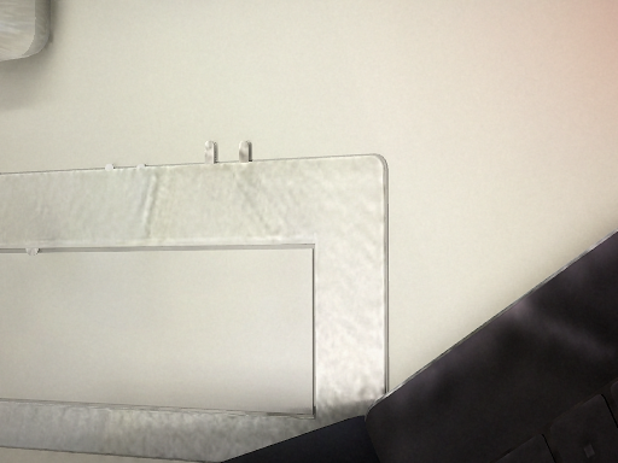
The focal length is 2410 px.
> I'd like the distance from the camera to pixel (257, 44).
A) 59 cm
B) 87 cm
A)
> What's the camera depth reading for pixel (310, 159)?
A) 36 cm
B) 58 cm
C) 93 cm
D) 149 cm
B)
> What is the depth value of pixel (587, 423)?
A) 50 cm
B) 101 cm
A)
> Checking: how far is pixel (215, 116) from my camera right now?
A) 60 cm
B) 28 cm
A)
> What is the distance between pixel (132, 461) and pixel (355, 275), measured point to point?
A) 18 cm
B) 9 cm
B)
